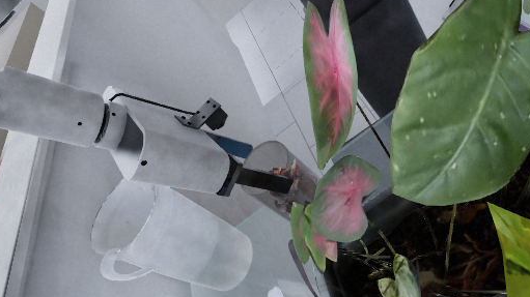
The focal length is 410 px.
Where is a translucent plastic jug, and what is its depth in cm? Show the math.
Location: (199, 250)
Edge pixels: (93, 223), (253, 257)
Span in pixels = √((253 − 93)² + (257 − 223)²) = 164 px
Physical span ≈ 25.1 cm
Distance from the camera = focal length × physical span ÷ span in pixels = 410 × 25.1 ÷ 164 = 62.8 cm
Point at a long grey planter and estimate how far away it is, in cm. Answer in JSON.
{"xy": [506, 221], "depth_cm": 14.7}
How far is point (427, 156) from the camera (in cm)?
23.1
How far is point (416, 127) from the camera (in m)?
0.234
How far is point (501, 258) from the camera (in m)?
0.387
